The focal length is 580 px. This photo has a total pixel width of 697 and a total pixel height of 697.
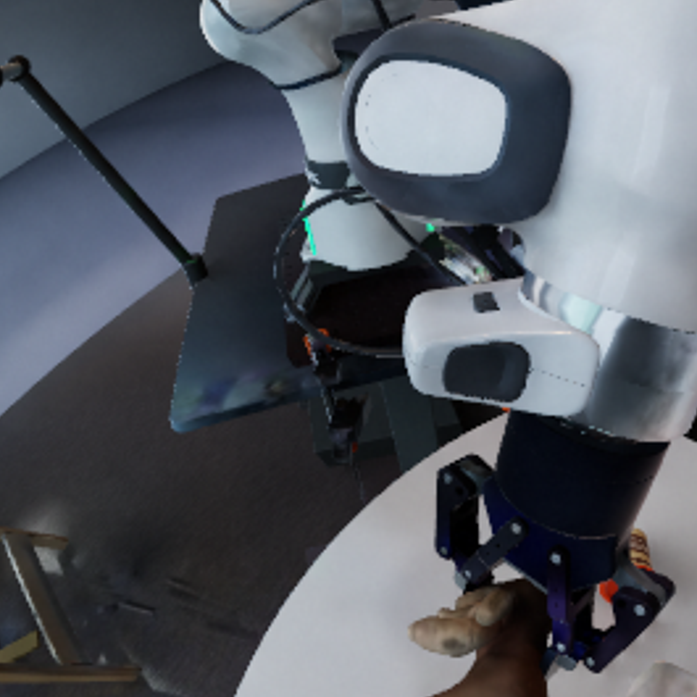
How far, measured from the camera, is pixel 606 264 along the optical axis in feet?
0.606

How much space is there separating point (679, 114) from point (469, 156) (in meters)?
0.073

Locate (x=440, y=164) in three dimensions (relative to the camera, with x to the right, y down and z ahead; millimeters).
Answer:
(32, -68, 204)

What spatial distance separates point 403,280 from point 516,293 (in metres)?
0.537

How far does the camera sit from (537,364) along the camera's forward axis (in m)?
0.200

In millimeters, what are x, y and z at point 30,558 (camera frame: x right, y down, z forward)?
(-926, 546, 1419)

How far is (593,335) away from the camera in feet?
0.628

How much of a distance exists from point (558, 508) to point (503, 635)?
0.110 m

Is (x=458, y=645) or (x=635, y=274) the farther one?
(x=458, y=645)

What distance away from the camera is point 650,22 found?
0.153m

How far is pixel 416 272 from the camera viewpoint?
0.776 meters

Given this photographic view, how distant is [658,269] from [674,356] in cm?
3.2

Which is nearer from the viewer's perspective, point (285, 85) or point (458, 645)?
point (458, 645)

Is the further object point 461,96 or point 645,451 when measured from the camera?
point 645,451

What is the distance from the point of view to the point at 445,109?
7.75 inches

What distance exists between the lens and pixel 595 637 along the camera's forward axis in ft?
0.835

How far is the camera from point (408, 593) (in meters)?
0.481
